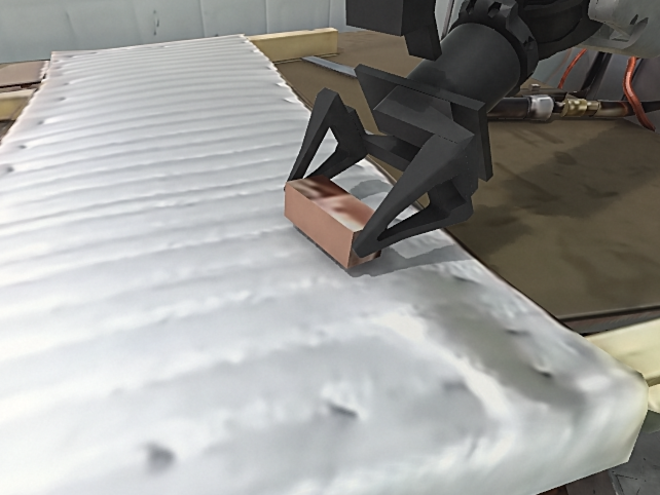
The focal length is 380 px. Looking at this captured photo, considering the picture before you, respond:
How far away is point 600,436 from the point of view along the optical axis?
0.233 m

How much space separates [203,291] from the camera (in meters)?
0.243

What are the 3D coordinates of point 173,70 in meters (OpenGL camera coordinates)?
(-0.286, 0.316, -0.650)

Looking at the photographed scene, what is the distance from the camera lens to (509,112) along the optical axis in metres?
0.677

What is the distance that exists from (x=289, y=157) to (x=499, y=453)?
12.30 inches

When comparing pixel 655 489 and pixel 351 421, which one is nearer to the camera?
pixel 351 421

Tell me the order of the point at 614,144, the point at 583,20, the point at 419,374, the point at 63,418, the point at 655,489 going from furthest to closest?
1. the point at 655,489
2. the point at 614,144
3. the point at 583,20
4. the point at 419,374
5. the point at 63,418

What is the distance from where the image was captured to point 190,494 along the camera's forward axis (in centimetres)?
15.6

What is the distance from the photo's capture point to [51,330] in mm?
208

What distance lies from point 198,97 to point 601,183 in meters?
0.534

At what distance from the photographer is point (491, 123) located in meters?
0.690

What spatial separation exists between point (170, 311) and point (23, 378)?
8.7 cm

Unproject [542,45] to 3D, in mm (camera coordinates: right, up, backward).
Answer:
(139, 139, -301)

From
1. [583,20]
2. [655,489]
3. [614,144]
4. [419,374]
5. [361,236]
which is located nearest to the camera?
[419,374]

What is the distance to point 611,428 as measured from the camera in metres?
0.235

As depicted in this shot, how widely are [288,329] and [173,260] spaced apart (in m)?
0.105

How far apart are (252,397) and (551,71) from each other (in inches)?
59.67

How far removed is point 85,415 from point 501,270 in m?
0.369

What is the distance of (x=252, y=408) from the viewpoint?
0.188 metres

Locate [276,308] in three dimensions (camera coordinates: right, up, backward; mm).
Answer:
(-37, -39, -239)

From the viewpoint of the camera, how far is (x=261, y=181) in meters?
0.371

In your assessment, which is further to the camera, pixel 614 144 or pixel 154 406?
pixel 614 144

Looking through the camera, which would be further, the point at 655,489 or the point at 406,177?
the point at 655,489
